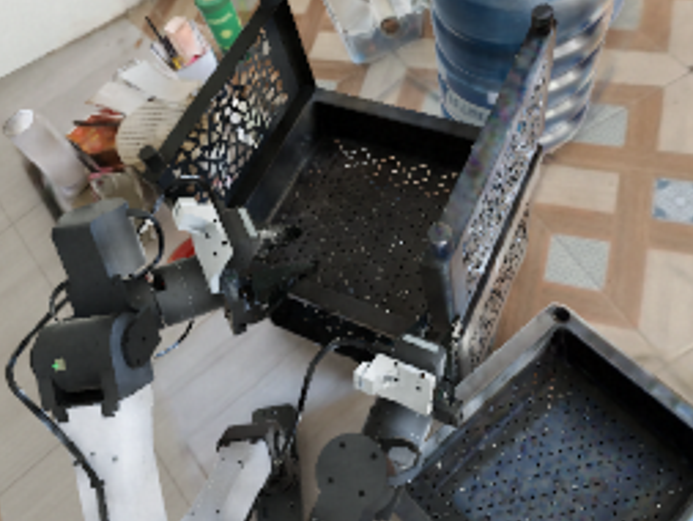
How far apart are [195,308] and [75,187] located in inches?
33.22

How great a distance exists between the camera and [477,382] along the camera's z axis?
29.45 inches

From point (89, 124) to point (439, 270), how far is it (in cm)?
98.8

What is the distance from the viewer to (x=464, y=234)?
496 mm

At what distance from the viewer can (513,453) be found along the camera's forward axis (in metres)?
0.765

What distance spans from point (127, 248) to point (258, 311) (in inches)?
5.24

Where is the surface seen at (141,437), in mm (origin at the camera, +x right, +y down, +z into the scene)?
(-165, 144, 474)

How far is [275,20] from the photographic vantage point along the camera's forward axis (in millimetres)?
752

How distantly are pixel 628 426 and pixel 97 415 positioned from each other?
660 millimetres

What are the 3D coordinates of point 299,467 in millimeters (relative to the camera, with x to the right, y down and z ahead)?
(-68, 315, 893)

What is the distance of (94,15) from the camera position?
147.2 cm

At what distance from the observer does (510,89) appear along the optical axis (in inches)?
21.59

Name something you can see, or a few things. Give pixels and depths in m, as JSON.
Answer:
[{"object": "black patterned plastic panel", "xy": [439, 281], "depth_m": 0.501}, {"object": "black crate", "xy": [582, 355], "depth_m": 0.798}]

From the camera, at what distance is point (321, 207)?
2.777 ft

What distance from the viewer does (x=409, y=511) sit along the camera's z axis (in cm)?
66.2
